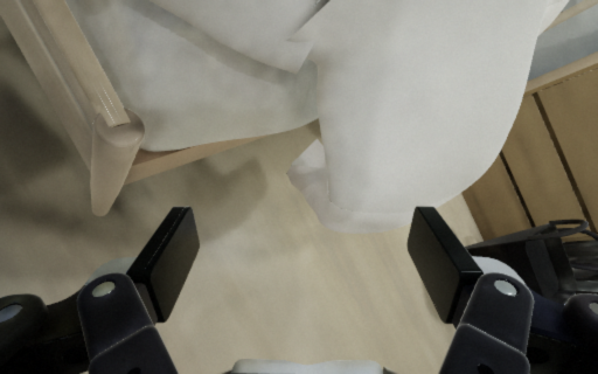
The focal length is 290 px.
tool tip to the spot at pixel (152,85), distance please 10.5 inches
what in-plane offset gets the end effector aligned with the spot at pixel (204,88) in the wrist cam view 4.2 inches left / 0.5 inches up
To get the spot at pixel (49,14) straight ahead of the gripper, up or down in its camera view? up
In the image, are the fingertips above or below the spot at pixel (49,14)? below
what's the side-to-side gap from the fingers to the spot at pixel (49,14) 10.0 inches left
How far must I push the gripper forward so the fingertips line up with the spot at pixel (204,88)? 9.1 inches
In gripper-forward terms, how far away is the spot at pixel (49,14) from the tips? 9.1 inches
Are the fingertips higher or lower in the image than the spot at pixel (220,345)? higher
